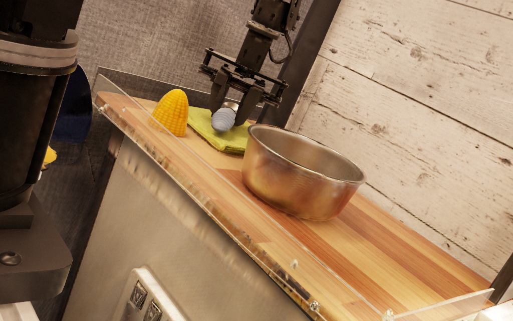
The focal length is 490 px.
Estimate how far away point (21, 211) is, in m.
0.221
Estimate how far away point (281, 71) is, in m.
0.619
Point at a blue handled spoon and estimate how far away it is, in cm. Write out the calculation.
Location: (227, 111)
Edges: (213, 114), (234, 119)
Apparent span = √((234 - 213)² + (119 - 114)²) = 22 px
Real span ≈ 2.3 cm
Depth = focal length · real span / apparent span = 490 · 2.3 / 22 = 51.2 cm
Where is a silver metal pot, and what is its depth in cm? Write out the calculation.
Location: (321, 174)
Edges: (245, 151), (350, 198)
Apparent span = √((350 - 245)² + (198 - 151)²) = 115 px
Real span ≈ 9.9 cm
Depth = focal length · real span / apparent span = 490 · 9.9 / 115 = 42.2 cm
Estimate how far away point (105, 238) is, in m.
0.517
